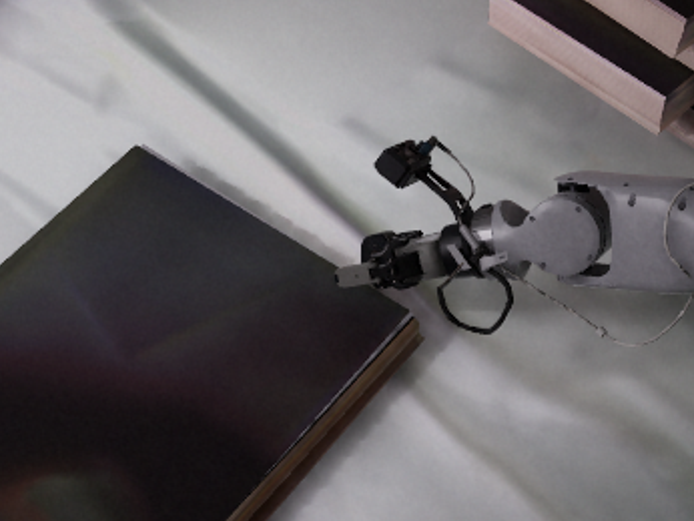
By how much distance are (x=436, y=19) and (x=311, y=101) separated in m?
0.214

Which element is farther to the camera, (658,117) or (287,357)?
(658,117)

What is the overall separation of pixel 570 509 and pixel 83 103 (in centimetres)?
76.2

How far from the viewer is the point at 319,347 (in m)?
1.410

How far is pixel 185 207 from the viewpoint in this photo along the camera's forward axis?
1520 millimetres

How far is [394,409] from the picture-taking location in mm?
1413

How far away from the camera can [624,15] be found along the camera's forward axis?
58.70 inches

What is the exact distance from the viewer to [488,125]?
5.429 ft

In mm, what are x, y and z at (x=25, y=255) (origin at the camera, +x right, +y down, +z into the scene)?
(-348, -5, 1475)

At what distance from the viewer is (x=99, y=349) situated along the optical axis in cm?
140.4

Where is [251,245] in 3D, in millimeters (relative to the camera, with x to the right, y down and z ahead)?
(-103, -16, 1489)

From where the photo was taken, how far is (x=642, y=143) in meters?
1.641

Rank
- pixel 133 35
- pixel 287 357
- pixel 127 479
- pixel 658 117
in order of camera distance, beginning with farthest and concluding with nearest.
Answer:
1. pixel 133 35
2. pixel 658 117
3. pixel 287 357
4. pixel 127 479

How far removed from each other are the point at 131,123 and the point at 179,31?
0.546 feet

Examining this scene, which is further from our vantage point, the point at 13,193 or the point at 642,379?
the point at 13,193

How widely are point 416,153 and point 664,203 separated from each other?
0.271 metres

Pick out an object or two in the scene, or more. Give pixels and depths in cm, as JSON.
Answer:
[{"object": "dark grey board", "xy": [315, 443], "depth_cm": 136.7}]

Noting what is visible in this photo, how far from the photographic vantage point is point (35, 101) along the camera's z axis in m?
1.667
